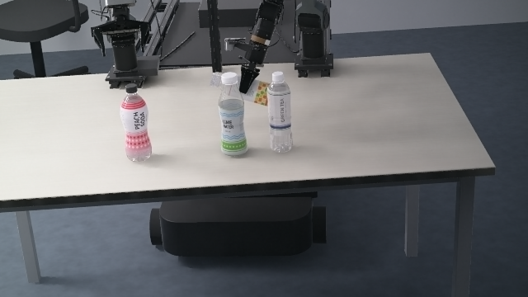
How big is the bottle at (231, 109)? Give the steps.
Actual span: about 20.2 cm
Endpoints: (230, 83), (234, 155)
Span in the image = sqrt((234 - 230)^2 + (155 - 83)^2) = 72 px
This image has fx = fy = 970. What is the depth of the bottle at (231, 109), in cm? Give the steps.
Distance from the camera = focal length * actual span / span in the image = 970 * 20.2 / 72 = 272.1 cm
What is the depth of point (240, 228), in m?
3.40
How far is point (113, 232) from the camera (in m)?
3.74
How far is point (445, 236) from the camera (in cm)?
360.1
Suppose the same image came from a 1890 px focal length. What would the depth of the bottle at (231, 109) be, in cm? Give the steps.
Distance from the camera = focal length * actual span / span in the image = 1890 * 20.2 / 72 = 530.2 cm
